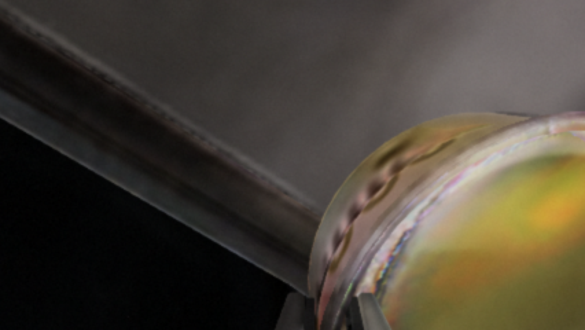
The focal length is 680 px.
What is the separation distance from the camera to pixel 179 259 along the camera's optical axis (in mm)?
367

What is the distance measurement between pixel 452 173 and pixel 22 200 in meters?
0.26

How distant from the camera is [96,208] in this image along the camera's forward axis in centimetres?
34.8

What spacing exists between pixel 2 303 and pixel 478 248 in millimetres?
270

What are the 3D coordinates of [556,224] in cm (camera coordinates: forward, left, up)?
(17.8, -7.0, -1.6)

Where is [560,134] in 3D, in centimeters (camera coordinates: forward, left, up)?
(16.6, -6.7, 0.8)

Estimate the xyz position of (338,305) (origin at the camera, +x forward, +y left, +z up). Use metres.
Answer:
(0.139, -0.009, -0.028)

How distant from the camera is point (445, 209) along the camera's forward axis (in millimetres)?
166

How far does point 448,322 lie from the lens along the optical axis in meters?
0.18

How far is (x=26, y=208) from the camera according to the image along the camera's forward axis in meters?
0.34

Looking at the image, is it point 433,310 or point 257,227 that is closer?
point 433,310

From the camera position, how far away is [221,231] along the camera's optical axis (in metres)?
0.23

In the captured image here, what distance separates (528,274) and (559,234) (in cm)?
1.4

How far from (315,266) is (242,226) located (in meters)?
0.06

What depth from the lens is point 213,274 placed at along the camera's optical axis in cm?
37.4

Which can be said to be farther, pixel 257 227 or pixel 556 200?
pixel 257 227

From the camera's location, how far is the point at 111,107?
0.20m

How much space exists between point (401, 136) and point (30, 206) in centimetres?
22.8

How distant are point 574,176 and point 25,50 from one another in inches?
5.93

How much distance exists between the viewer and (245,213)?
8.62 inches
